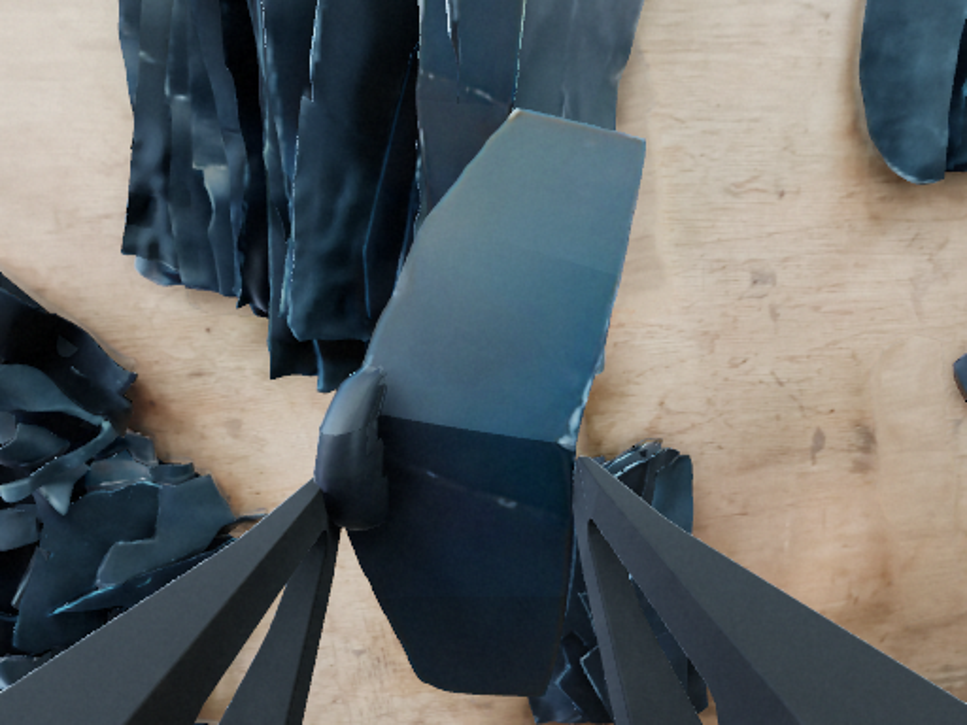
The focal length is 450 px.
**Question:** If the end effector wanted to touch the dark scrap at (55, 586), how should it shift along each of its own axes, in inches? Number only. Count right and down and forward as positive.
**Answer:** -8.2, 5.1, 2.6

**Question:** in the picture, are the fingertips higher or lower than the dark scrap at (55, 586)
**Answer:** higher

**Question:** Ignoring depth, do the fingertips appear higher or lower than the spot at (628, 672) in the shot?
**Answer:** higher

